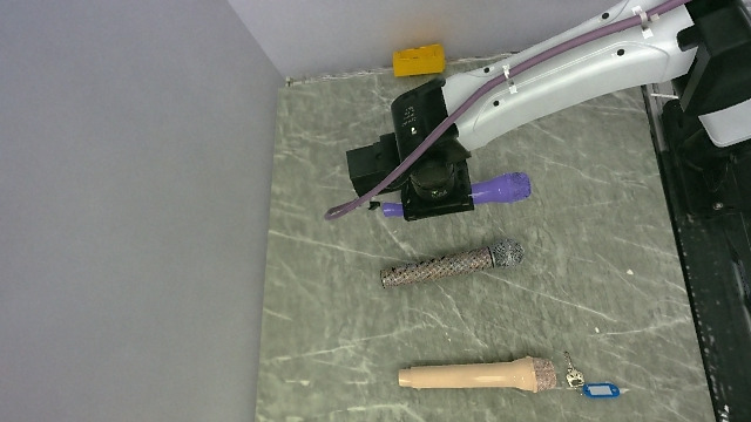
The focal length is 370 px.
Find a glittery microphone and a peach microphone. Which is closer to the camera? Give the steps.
Glittery microphone: at (427, 269), depth ≈ 61.4 cm
Peach microphone: at (514, 376), depth ≈ 54.6 cm
Comparison: 54.6 < 61.4
Closer: peach microphone
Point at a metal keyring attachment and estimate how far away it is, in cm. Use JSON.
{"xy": [573, 375], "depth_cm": 56.4}
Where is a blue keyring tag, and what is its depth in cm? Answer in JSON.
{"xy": [608, 390], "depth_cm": 54.5}
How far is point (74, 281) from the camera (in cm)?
35.8
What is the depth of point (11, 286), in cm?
30.6
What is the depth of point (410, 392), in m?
0.606
